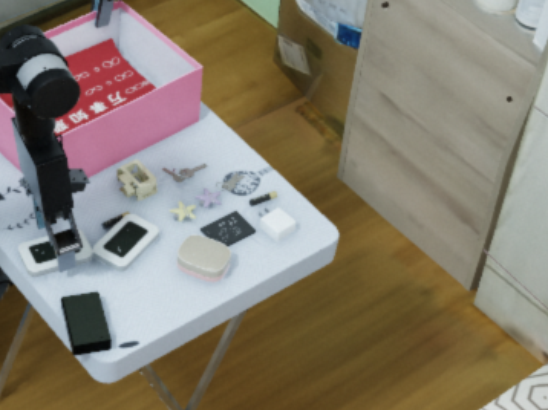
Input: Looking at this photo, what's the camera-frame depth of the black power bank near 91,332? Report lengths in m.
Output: ~1.61 meters.
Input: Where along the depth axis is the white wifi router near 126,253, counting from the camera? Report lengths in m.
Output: ~1.72 meters.
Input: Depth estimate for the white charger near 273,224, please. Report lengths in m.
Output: ~1.78 meters.
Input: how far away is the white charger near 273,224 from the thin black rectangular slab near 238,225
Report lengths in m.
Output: ~0.05 meters.
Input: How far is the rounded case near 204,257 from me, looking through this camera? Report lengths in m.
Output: ~1.72 meters.
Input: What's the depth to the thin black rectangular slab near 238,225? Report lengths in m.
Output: ~1.80 meters.
